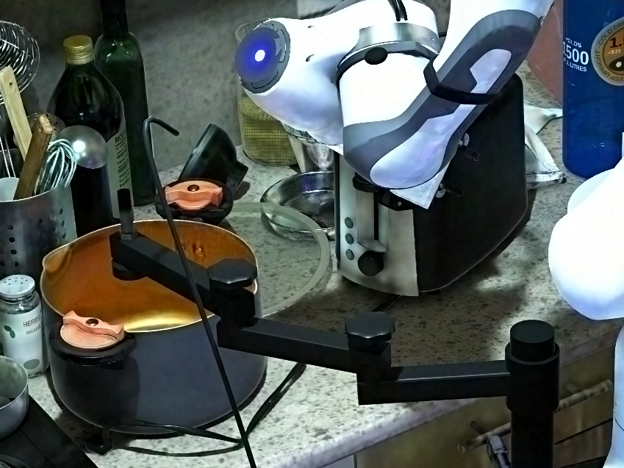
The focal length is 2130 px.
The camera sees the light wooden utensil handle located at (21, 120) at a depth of 7.4 ft.
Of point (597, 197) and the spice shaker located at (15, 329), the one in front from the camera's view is point (597, 197).
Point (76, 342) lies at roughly 6.7 ft from the camera.
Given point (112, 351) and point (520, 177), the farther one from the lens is point (520, 177).
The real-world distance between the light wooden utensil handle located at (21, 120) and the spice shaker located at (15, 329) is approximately 0.7 ft.
